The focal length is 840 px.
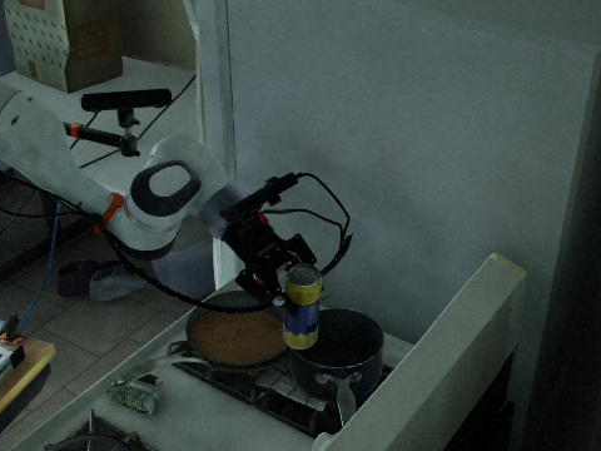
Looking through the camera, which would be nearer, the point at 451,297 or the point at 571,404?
the point at 451,297

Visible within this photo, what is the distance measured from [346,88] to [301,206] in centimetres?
28.9

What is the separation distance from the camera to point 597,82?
4.010 ft

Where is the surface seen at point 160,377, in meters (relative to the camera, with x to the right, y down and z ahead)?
(-0.254, 0.276, 1.539)

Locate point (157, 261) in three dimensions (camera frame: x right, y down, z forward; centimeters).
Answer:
(-54.6, 13.6, 322.7)

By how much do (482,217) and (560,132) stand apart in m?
0.215

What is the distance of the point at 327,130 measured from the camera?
1524 mm

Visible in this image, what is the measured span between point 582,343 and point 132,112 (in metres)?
1.065

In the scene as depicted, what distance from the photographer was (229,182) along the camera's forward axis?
1357 mm

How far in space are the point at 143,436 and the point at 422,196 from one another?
0.626 metres

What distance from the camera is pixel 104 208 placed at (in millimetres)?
1387

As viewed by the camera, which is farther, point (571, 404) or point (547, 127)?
point (571, 404)

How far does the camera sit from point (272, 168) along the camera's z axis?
1.650m

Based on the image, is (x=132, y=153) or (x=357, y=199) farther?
(x=132, y=153)

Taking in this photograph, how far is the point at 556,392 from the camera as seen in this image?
1725mm

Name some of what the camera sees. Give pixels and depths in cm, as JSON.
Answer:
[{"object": "grey frying pan", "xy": [147, 368], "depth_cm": 138.9}, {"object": "scrubbing brush", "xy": [135, 397], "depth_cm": 145.1}, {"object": "grate", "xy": [92, 427], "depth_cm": 138.8}]

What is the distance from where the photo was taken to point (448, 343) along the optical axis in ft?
3.959

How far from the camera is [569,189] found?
1.290m
